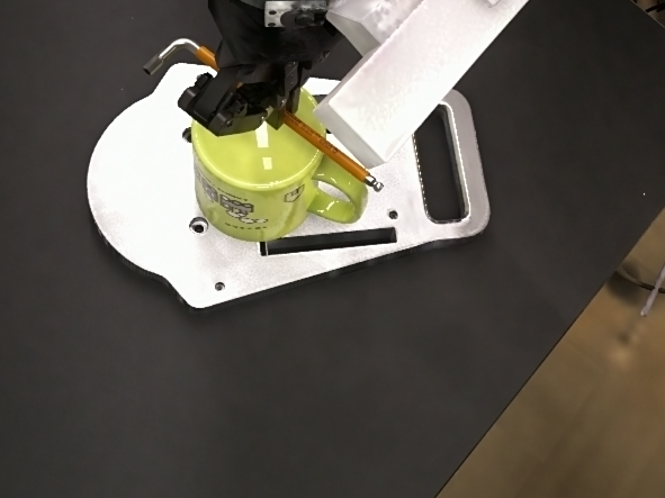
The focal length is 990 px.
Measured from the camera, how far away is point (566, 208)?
2.525 feet

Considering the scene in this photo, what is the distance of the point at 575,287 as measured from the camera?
748mm

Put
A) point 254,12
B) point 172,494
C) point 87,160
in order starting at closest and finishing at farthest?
1. point 254,12
2. point 172,494
3. point 87,160

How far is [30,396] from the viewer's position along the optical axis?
0.692 metres

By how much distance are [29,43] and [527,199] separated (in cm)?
39.3

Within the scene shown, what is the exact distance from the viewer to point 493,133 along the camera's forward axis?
786 mm

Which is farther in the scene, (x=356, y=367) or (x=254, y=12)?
(x=356, y=367)

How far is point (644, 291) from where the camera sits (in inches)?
61.79

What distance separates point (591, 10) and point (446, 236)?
0.864 feet

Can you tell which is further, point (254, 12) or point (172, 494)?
point (172, 494)

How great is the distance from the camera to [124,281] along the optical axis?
72.2 centimetres

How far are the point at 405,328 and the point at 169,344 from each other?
16.4 centimetres

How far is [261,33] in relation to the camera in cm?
46.5

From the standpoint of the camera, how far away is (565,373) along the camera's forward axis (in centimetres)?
151.4

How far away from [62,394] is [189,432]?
0.282 feet

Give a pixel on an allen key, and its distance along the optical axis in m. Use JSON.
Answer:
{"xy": [378, 187], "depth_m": 0.602}

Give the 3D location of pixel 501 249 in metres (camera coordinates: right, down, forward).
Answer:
(0.129, 0.000, 0.754)

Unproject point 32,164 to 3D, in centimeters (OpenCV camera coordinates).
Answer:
(-21.0, -6.1, 74.4)
